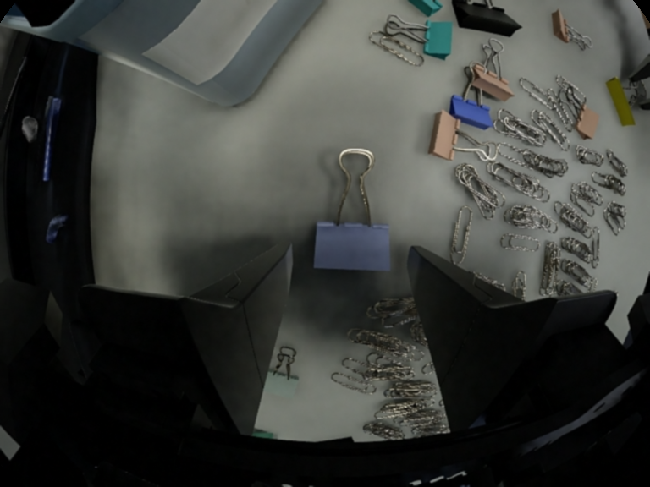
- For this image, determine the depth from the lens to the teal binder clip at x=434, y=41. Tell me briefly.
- Estimated at 9.6 centimetres.
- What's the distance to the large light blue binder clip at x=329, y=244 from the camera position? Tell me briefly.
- About 11.7 centimetres.
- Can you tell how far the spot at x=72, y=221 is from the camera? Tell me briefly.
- Depth: 12.4 centimetres.
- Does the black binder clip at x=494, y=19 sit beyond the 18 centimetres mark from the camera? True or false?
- False
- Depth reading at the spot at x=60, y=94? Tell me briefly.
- 10.4 centimetres or so.
